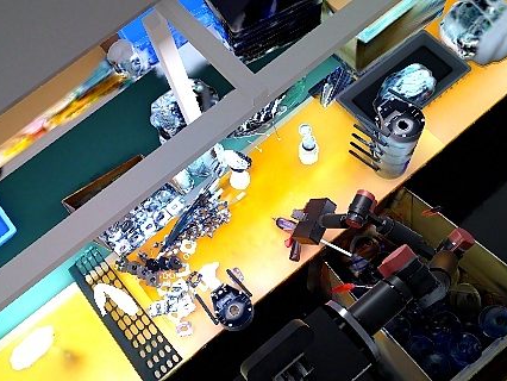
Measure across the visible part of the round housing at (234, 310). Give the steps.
Physical span ≈ 15.0 cm
Edges: (216, 288), (246, 326)
Span in the image = √((246 − 216)² + (326 − 288)²) = 48 px
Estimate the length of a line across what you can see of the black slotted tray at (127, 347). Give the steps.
Physical span ≈ 12.8 cm
Edges: (105, 328), (137, 303)
Span in the image = √((137 − 105)² + (328 − 303)²) = 41 px
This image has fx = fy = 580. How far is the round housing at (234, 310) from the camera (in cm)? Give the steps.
Depth = focal length × physical span / span in the image = 580 × 15.0 / 48 = 181.2 cm
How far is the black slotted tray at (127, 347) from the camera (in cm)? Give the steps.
Depth = focal length × physical span / span in the image = 580 × 12.8 / 41 = 181.1 cm
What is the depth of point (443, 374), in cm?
201.9
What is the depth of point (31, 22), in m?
1.263
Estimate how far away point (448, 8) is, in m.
2.172
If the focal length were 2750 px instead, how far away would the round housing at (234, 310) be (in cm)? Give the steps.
Depth = focal length × physical span / span in the image = 2750 × 15.0 / 48 = 859.4 cm
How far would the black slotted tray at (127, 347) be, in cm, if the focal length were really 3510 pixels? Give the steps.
Depth = focal length × physical span / span in the image = 3510 × 12.8 / 41 = 1095.8 cm
